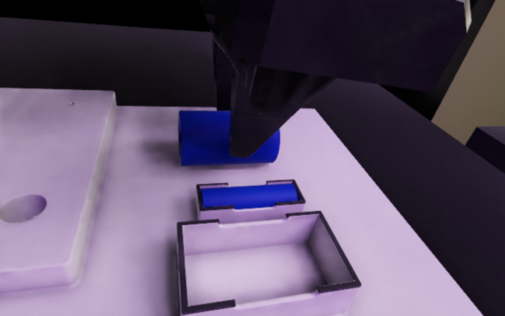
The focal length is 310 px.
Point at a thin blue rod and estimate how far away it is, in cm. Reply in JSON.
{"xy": [272, 196], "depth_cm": 16.0}
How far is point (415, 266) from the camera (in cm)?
15.2
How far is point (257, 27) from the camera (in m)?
0.066
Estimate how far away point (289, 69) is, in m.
0.072
